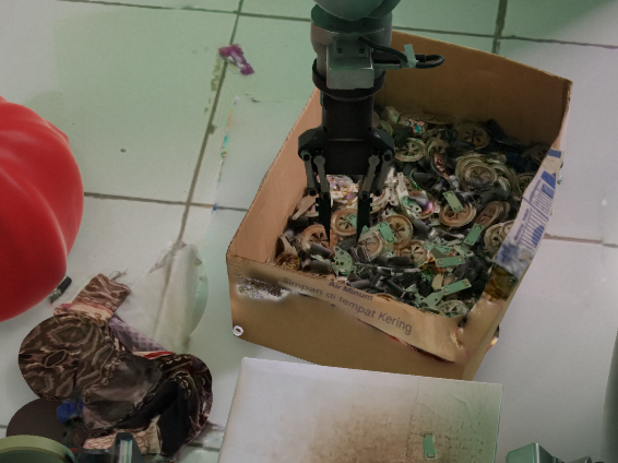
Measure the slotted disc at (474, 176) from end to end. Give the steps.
Real size ≈ 3.7 cm
Endpoints: (462, 176), (497, 176)
Size in the image = 497 - 462 = 35 px
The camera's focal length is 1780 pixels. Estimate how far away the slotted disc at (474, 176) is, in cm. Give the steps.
Depth = focal length * real size / size in the image = 1780 * 3.7 / 35 = 188.2 cm
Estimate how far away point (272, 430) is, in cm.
153.9
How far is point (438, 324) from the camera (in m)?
1.647
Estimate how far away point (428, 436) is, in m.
1.532
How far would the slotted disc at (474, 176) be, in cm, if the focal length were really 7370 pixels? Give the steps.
Depth = focal length * real size / size in the image = 7370 * 3.7 / 35 = 779.1 cm
